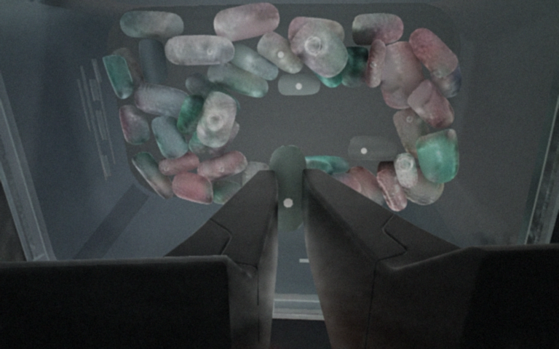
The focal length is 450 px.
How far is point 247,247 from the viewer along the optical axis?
6.6 cm

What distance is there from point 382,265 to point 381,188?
0.408 ft

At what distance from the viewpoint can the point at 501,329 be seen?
0.137 ft

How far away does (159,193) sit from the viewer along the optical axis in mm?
196

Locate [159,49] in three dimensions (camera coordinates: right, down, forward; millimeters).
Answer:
(-46, -48, 170)

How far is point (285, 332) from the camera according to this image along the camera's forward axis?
23.2 cm

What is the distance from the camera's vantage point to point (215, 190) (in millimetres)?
191

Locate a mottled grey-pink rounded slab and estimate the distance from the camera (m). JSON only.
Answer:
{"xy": [366, 24], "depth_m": 0.157}

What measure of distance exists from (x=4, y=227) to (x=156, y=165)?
0.095 metres

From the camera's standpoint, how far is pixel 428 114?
0.542 feet

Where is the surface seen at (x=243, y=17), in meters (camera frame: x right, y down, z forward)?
(-0.013, -0.057, 0.160)

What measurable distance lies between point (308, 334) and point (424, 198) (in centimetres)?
9.9

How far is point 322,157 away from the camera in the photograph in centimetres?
18.2

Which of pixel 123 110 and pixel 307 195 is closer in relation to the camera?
pixel 307 195

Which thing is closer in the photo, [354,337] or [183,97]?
[354,337]

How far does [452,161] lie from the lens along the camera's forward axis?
17.2 cm

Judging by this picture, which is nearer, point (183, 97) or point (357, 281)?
point (357, 281)

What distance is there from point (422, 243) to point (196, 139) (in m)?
0.132
